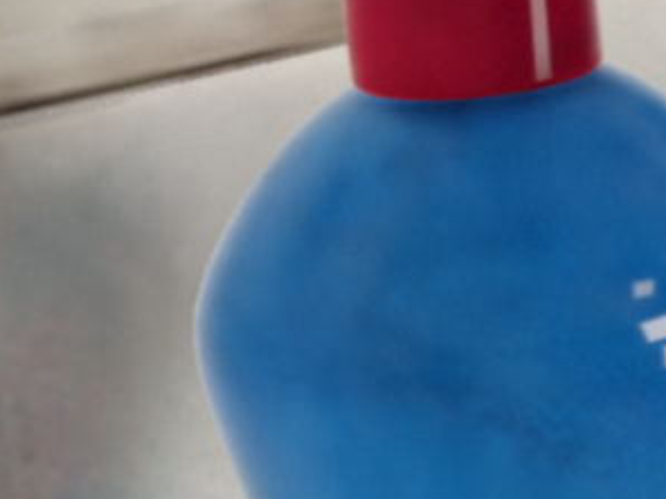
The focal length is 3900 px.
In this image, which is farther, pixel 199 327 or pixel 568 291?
pixel 199 327

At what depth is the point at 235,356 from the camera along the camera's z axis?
0.41m

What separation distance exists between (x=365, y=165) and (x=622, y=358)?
0.04m

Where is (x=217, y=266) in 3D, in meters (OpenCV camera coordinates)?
(-0.013, 0.002, 0.424)

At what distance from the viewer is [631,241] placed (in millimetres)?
402

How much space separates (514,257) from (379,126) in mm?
24

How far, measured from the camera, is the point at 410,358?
399mm

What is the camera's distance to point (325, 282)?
0.41 metres

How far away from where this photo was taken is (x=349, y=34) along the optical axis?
16.54 inches

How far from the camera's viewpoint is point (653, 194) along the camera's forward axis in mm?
407

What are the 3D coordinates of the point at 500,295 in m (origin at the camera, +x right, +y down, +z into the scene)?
(0.017, 0.005, 0.398)

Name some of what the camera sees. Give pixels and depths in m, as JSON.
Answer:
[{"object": "blue cleaner bottle", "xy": [453, 318], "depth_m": 0.398}]

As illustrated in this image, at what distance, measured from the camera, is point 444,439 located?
40.0 centimetres

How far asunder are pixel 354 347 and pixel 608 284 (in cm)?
2.7

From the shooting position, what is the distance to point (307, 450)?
16.08 inches
